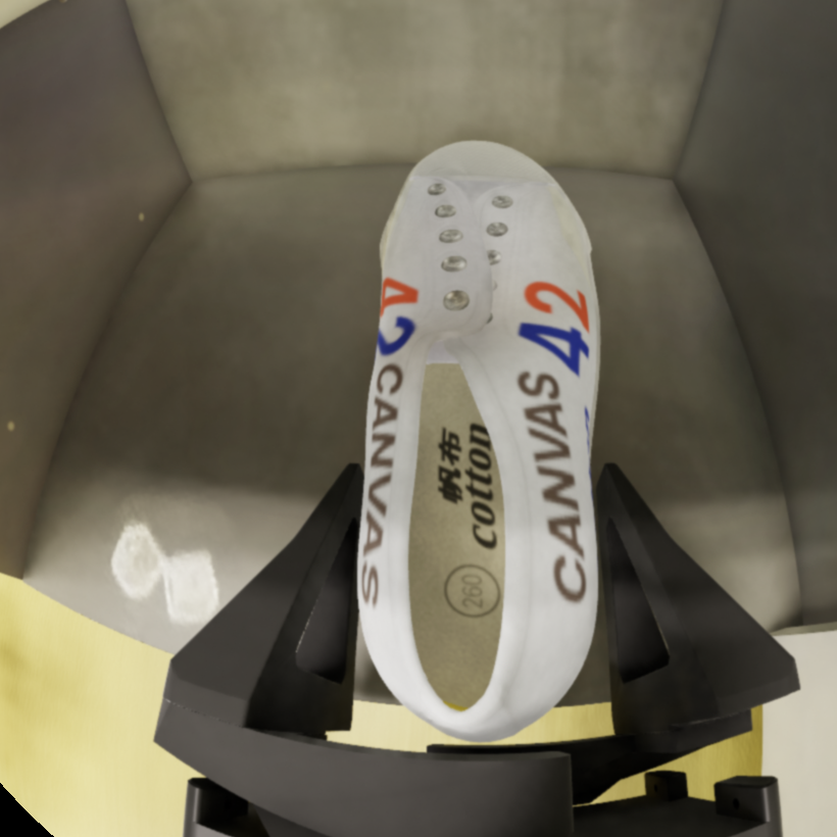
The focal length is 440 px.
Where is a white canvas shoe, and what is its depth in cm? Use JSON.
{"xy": [441, 600], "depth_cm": 11.6}
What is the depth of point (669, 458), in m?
0.170
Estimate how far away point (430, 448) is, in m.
0.144
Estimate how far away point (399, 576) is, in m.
0.074
